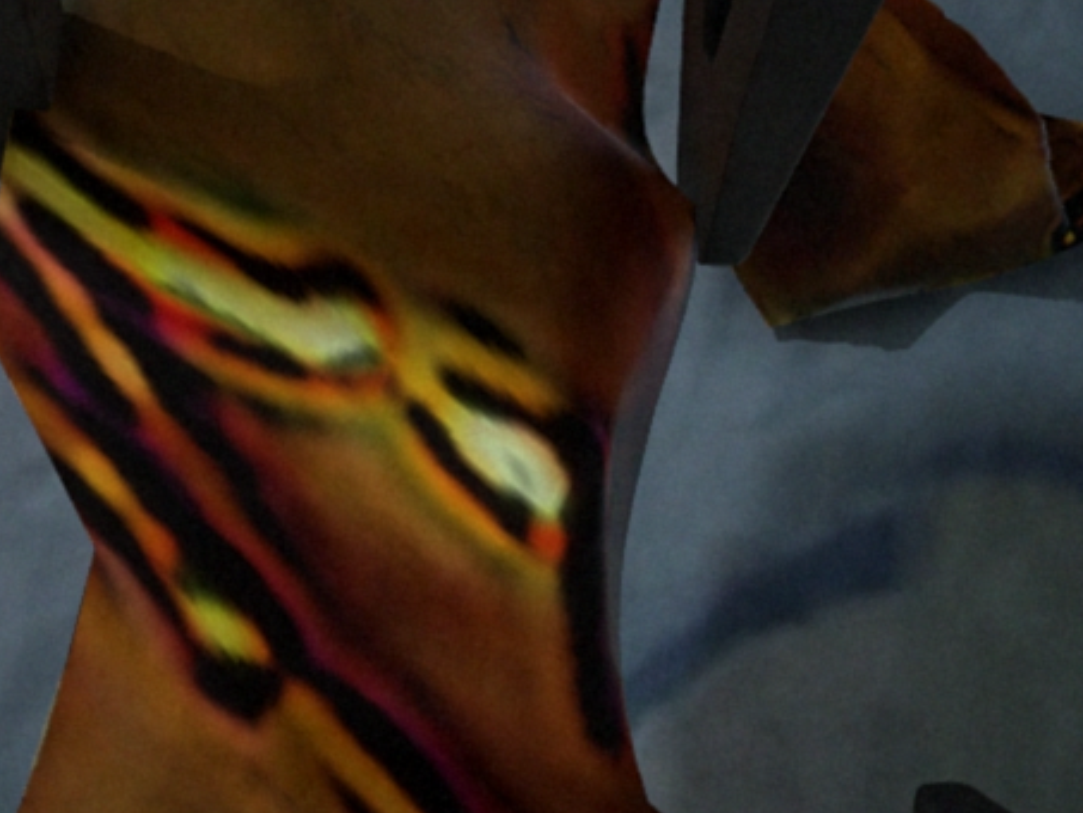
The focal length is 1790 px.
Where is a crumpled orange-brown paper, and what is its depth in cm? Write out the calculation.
Pixel: (359, 170)
Opposite edges: (14, 391), (661, 389)
Size in the image = √((661 - 14)² + (391 - 389)²) = 647 px
Actual size ≈ 4.0 cm
Distance = focal length · actual size / size in the image = 1790 · 4.0 / 647 = 11.1 cm
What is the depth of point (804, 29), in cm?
11.7
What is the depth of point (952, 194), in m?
0.208
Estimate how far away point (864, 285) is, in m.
0.208
